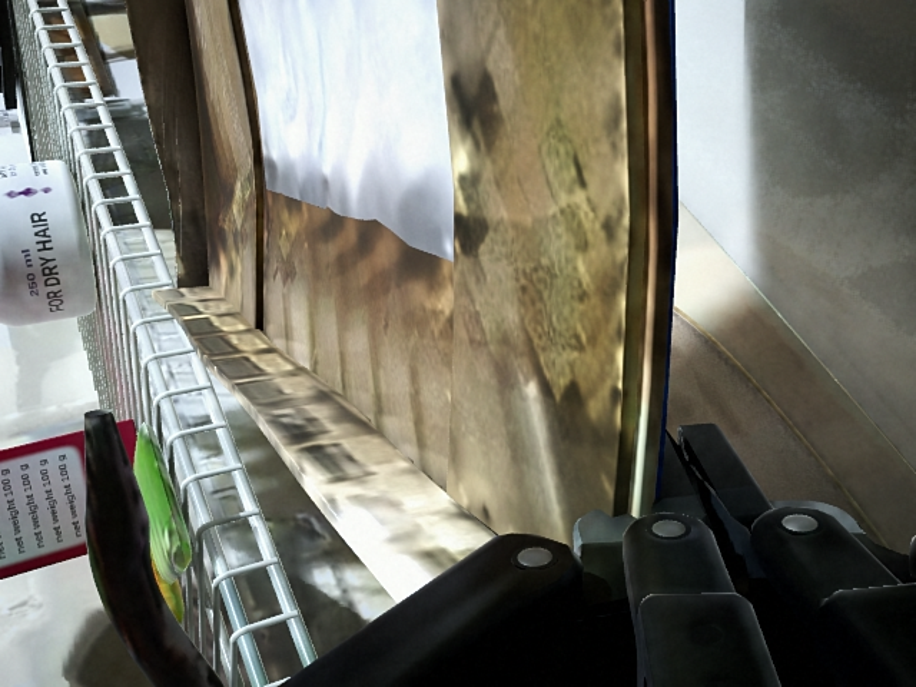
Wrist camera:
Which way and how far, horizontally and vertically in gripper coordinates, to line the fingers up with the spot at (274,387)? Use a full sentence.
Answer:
Move the gripper 0.089 meters to the left and 0.014 meters down.
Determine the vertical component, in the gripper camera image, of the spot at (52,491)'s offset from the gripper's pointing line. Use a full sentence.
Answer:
In the tool frame, the up-or-down offset from the tool line to the spot at (52,491) is 0.150 meters down.
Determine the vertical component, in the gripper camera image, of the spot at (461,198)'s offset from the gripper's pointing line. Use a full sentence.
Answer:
In the tool frame, the up-or-down offset from the tool line to the spot at (461,198) is 0.047 meters up.
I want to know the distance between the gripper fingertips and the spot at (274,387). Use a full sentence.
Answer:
The separation between the fingertips and the spot at (274,387) measures 0.125 meters.
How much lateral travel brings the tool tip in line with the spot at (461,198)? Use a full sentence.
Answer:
The lateral offset of the spot at (461,198) from the gripper fingertips is 0.037 meters to the left.
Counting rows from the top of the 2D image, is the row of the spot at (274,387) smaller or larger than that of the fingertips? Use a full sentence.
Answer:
The row number is smaller for the spot at (274,387).
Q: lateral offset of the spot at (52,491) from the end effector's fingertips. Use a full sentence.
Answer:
In the left-right direction, the spot at (52,491) is displaced from the claw by 0.259 meters to the left.
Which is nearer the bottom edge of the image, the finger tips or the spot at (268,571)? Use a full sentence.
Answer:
The spot at (268,571) is nearer the bottom of the image than the finger tips.
